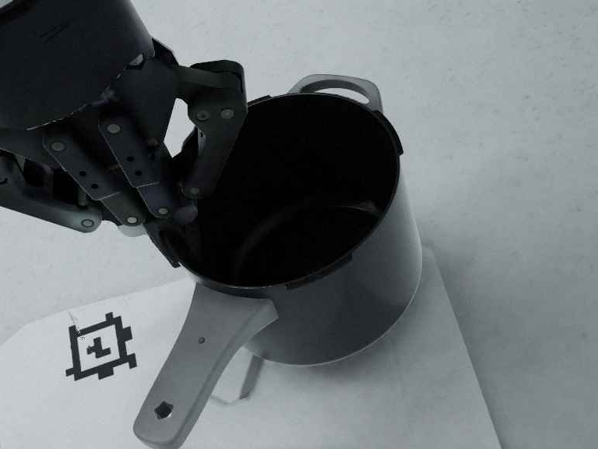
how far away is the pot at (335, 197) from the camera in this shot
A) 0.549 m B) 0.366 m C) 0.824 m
A) 0.549 m
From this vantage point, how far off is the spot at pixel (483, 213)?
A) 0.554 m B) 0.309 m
A) 0.554 m
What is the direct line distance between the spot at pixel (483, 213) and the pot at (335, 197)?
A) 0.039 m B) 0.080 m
B) 0.080 m
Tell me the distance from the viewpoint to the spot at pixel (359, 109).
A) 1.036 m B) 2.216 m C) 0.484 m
C) 0.484 m
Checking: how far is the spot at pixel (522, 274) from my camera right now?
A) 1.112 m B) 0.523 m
B) 0.523 m
